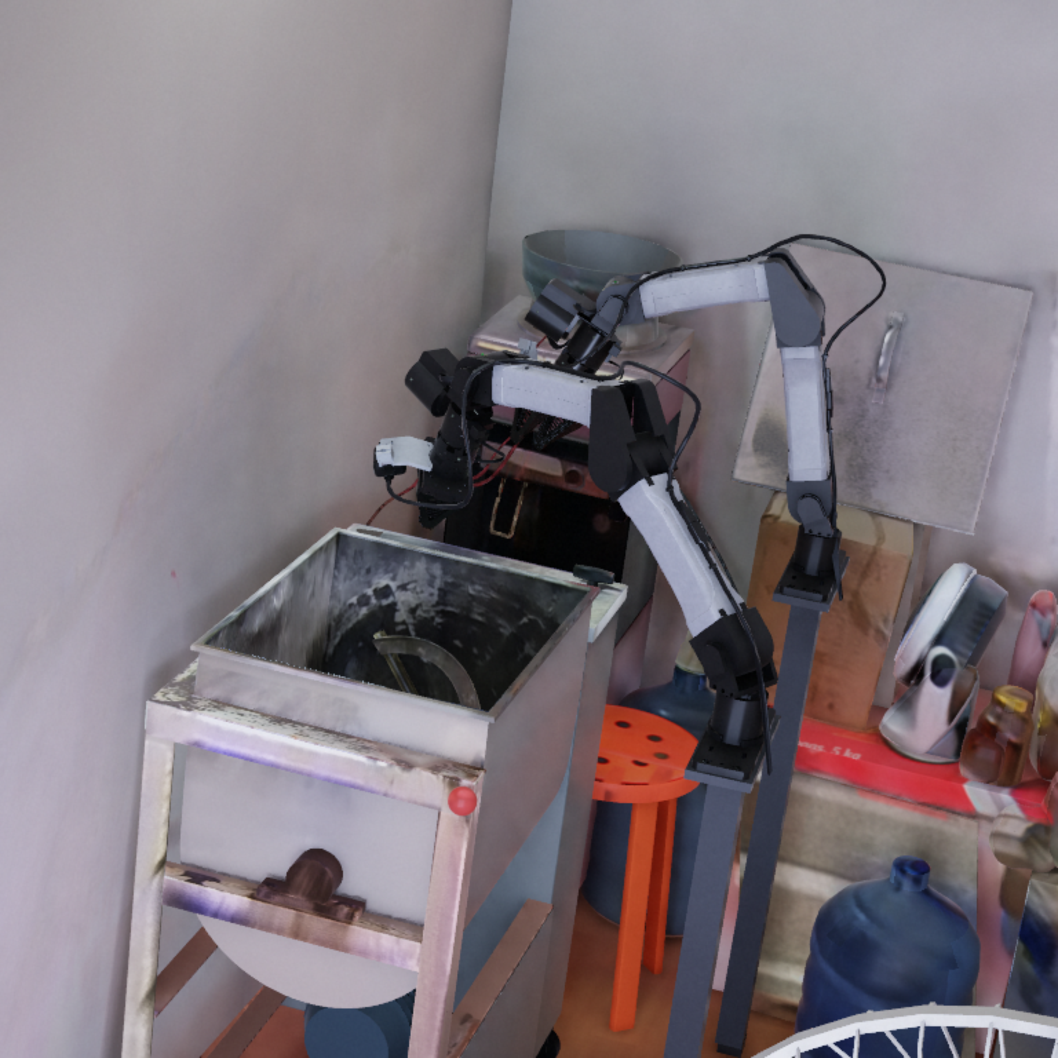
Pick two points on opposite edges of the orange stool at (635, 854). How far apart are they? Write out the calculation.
True size ≈ 49.2 cm
Opposite edges: (610, 1030), (656, 715)
Apparent size = √((656 − 610)² + (1030 − 715)²) = 318 px
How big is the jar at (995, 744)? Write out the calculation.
True size ≈ 10.8 cm
Opposite edges: (986, 783), (1003, 715)
Apparent size = √((1003 − 986)² + (783 − 715)²) = 70 px
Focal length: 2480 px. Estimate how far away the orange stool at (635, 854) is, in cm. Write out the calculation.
Depth = focal length × true size / apparent size = 2480 × 49.2 / 318 = 383.7 cm
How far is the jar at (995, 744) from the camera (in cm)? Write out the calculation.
Depth = focal length × true size / apparent size = 2480 × 10.8 / 70 = 382.6 cm
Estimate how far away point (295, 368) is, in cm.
337.4
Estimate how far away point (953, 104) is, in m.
3.841
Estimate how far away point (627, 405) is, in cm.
303.3
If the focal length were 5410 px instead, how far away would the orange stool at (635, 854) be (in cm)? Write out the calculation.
Depth = focal length × true size / apparent size = 5410 × 49.2 / 318 = 837.0 cm
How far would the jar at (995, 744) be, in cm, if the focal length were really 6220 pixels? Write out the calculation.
Depth = focal length × true size / apparent size = 6220 × 10.8 / 70 = 959.7 cm
